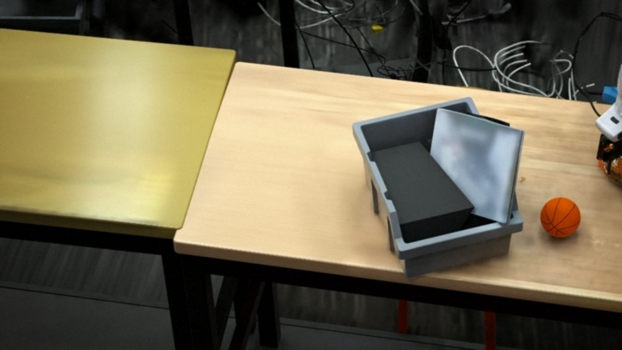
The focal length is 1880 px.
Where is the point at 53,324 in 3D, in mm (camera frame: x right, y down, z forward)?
(-729, 424, 5332)

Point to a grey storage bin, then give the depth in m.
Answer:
(422, 254), 3.971 m

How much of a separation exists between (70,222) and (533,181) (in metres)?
1.042

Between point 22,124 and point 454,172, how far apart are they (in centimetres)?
104.9

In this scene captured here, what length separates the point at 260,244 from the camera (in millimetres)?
4135

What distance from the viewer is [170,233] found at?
13.737 ft

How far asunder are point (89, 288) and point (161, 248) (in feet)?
3.997

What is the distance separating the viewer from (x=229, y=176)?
4.283m

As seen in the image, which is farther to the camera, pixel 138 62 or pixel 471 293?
pixel 138 62

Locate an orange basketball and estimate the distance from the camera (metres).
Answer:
[558, 217], 4.053 metres

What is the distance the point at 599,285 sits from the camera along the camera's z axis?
13.161 feet

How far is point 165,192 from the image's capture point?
4.250 metres

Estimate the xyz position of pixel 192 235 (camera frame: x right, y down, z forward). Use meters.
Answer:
(-0.262, 0.133, 4.162)

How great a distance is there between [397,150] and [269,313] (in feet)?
3.607

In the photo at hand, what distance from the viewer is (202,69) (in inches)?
178.40

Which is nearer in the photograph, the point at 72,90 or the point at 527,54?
the point at 72,90

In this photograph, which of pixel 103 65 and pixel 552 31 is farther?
pixel 552 31

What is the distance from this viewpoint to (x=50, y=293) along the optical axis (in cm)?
541.3

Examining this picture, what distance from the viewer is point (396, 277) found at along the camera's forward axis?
13.380ft
